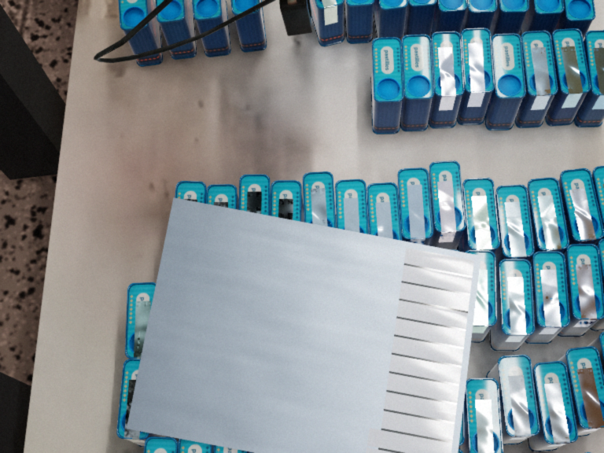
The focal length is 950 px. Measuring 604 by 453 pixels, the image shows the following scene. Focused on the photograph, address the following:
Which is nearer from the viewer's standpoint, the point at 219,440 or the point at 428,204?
the point at 219,440

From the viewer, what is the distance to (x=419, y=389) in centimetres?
96.6

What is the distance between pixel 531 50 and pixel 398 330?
36.4cm

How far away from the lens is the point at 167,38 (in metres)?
1.16

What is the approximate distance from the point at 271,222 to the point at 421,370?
0.22m

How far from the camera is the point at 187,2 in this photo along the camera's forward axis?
1172 millimetres

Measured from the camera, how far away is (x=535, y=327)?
1.01 m

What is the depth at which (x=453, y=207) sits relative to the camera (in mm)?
1030

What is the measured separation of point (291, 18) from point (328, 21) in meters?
0.19

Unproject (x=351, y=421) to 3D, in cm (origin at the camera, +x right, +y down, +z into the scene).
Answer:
(5.1, 19.8, 95.9)

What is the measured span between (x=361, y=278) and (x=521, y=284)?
0.17m

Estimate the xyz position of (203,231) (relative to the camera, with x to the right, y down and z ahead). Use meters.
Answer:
(-0.107, 0.006, 1.030)

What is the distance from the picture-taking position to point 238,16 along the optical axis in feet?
3.18

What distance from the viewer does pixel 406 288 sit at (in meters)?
1.00

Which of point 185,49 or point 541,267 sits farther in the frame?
point 185,49

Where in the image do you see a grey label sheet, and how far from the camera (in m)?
(351, 314), 0.995 m

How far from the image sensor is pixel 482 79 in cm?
107.6

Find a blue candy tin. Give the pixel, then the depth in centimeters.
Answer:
(422, 91), 108.2 centimeters
